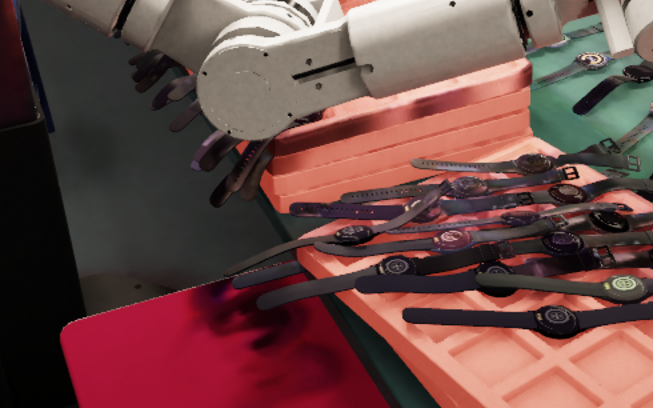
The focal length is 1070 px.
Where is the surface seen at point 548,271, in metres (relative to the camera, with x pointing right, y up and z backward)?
(0.212, -0.064, -1.041)

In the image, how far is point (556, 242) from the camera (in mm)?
1070

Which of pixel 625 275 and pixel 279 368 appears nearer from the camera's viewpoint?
pixel 625 275

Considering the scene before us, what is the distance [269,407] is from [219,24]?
445mm

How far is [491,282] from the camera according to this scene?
3.327 feet

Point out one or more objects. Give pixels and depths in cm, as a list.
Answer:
- dark watch (559, 239): 107.4 cm
- black watch (605, 87): 144.5 cm

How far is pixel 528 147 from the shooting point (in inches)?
48.82

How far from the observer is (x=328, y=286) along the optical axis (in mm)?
1041

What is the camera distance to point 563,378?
942mm

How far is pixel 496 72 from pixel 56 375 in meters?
0.842

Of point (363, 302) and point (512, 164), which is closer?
point (363, 302)

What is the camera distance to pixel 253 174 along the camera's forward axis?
3.888ft

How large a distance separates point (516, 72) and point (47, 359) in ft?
2.763

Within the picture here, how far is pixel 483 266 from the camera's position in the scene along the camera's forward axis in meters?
1.046

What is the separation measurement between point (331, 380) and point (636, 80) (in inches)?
24.67

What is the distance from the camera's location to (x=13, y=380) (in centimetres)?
162.6

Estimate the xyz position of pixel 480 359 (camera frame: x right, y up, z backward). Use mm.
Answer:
(137, -138, -967)

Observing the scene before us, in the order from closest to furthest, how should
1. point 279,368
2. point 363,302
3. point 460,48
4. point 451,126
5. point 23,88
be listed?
point 460,48 < point 363,302 < point 279,368 < point 451,126 < point 23,88
